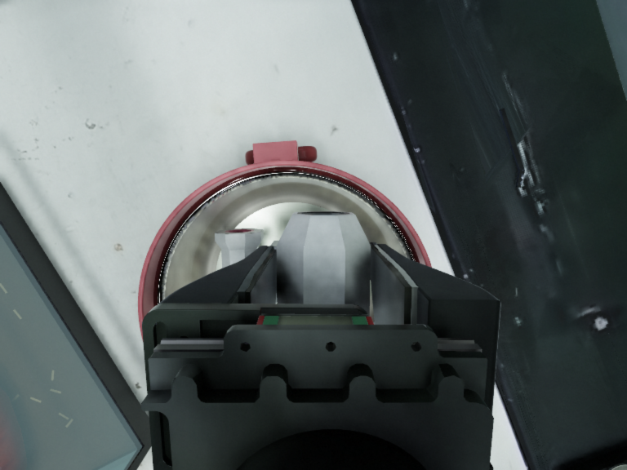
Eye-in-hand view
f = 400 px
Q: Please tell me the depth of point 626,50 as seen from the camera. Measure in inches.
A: 9.7 inches
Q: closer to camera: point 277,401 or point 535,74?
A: point 277,401
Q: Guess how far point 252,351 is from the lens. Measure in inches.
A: 3.7 inches
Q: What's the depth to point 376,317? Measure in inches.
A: 6.6 inches
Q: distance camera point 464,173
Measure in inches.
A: 10.0 inches
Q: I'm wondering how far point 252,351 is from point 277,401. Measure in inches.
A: 0.5 inches
